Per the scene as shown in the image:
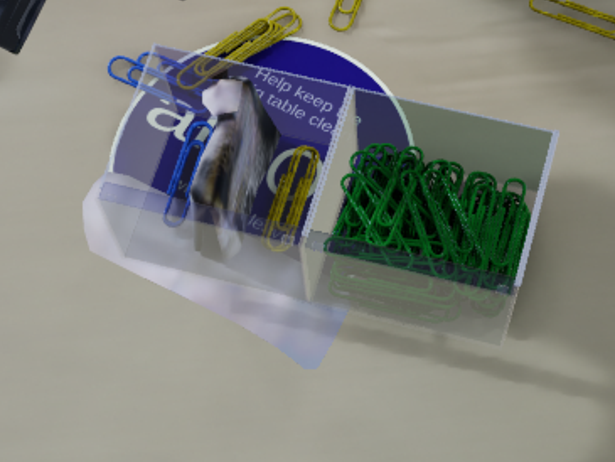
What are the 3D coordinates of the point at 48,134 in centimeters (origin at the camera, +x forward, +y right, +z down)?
(74.5, -11.1, -4.2)

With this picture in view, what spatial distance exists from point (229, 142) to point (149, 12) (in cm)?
11.5

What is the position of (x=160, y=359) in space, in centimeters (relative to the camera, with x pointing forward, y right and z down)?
(69.5, -5.9, 5.2)

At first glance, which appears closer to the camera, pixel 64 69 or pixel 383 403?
pixel 383 403

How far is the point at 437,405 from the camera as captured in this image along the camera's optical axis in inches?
26.79

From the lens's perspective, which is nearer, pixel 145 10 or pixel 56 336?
pixel 56 336

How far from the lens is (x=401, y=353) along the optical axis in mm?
691

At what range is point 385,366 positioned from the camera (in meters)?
0.69

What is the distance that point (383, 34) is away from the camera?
2.485 feet

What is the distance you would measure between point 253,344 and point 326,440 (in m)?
0.05

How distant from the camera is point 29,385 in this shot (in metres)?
0.69

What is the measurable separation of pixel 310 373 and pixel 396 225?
0.07 meters

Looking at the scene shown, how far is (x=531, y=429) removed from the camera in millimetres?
674

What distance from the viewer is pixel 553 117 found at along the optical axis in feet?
2.41

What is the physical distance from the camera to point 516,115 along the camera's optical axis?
2.415ft

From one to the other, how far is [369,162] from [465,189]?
41mm
